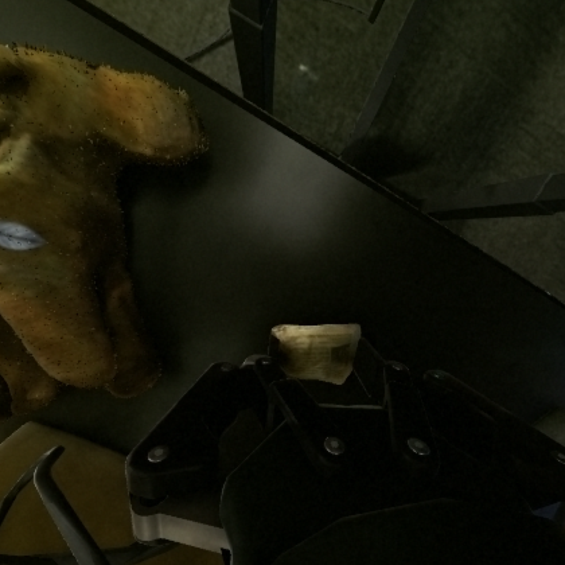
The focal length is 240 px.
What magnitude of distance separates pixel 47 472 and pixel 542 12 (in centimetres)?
147.4

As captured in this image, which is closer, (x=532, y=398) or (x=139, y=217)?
(x=139, y=217)

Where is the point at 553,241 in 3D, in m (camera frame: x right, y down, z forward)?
(1.055, -0.148, 0.936)

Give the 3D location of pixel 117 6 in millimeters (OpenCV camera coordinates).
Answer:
(-467, -774, 766)

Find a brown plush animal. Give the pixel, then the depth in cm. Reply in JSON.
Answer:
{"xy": [67, 163], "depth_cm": 11.6}

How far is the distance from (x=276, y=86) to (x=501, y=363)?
936mm

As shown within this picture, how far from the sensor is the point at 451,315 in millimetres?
185

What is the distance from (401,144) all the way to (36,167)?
994 millimetres

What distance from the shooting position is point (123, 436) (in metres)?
0.191

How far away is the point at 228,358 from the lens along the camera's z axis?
0.184 meters

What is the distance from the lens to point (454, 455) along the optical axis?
7.2 centimetres

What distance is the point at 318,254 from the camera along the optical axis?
17.3 centimetres

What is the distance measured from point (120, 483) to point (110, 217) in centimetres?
18.4

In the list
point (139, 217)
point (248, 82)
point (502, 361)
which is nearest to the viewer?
point (139, 217)

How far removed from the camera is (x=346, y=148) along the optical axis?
0.732 m

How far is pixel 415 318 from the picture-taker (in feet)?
0.605

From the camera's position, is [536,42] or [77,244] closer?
[77,244]

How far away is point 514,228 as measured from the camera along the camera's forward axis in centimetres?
92.1
